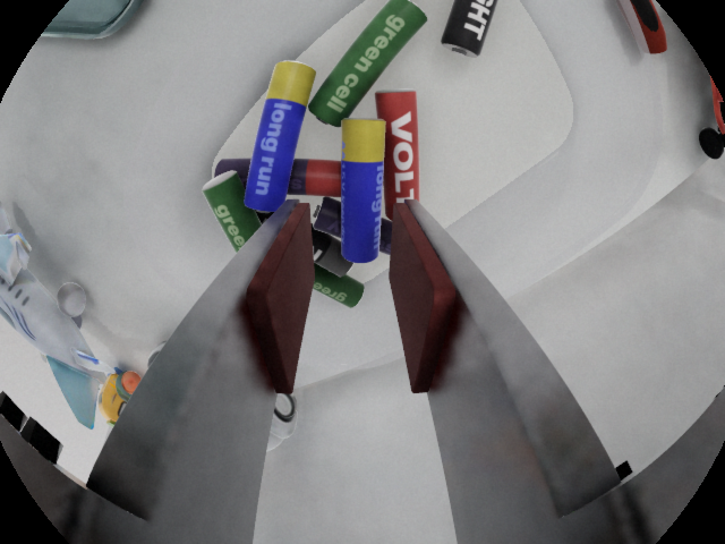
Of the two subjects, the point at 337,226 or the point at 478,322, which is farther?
the point at 337,226

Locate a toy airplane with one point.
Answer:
(68, 343)

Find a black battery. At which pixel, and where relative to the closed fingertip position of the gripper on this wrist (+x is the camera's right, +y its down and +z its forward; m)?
(459,30), offset (0.033, -0.066, -0.018)

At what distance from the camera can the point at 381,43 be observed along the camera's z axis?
61 millimetres

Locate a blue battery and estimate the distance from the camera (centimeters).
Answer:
[359,212], 8.7 centimeters

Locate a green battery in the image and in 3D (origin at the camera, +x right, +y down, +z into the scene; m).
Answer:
(337, 101), at (-0.008, -0.052, 0.073)

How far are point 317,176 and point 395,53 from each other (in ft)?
0.162

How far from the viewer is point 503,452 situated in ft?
0.063

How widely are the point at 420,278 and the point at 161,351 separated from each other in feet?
0.121

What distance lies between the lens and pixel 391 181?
0.093 metres

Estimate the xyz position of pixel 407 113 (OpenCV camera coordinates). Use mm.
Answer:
(14, -50, 77)

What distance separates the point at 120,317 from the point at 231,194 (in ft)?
0.620

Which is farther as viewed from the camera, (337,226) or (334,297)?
(334,297)

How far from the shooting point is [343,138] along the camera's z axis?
0.078 metres

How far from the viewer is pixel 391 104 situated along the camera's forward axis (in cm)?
7.5

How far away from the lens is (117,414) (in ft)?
0.605

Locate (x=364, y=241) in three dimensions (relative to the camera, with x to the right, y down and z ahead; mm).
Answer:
(1, -10, 92)

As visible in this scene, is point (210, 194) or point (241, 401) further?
point (210, 194)

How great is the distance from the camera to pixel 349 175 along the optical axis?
0.268 ft

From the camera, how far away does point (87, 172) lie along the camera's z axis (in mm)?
88

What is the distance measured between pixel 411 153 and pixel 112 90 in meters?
0.136
